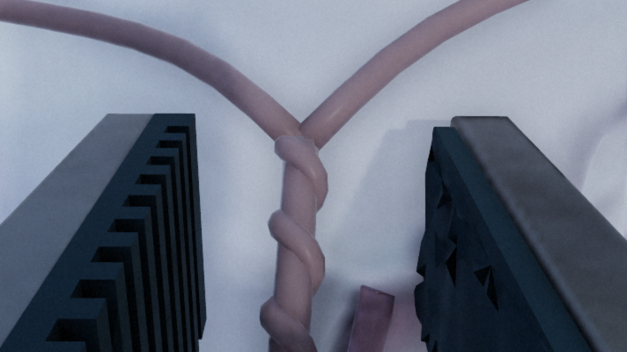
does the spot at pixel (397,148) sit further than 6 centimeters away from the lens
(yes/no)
Yes
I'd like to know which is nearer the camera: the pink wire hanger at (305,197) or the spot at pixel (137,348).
The spot at pixel (137,348) is nearer the lens.
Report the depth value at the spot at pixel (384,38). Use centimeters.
Its depth is about 9.1 centimeters.
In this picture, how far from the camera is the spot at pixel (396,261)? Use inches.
It's about 3.0 inches away.
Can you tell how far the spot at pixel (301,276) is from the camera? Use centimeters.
Maybe 6.7 centimeters.
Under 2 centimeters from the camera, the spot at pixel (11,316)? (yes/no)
No
